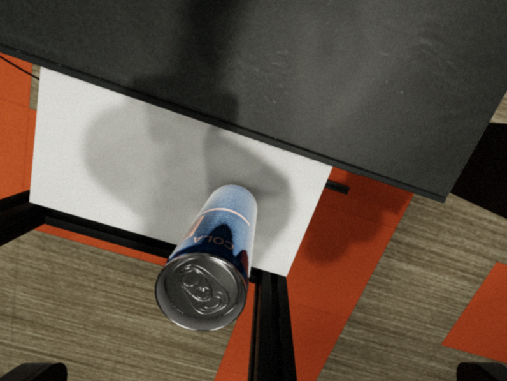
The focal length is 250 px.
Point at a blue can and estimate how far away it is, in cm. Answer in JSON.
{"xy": [193, 297], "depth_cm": 14.1}
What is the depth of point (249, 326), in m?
1.178
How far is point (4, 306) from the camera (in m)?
1.134
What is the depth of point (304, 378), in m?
1.270
